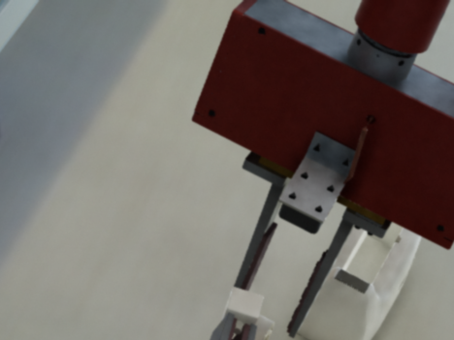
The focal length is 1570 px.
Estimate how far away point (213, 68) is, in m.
0.86
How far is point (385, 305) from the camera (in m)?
1.01
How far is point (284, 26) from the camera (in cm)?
85.1
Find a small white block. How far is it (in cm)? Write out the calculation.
Position in the image: (236, 302)
Opposite edges: (225, 306), (257, 317)
Size in the image = sqrt((257 - 225)^2 + (317 - 306)^2) = 34 px
Real size: about 1.8 cm
Distance = focal length * real size / size in the image = 1570 * 1.8 / 34 = 83.1 cm
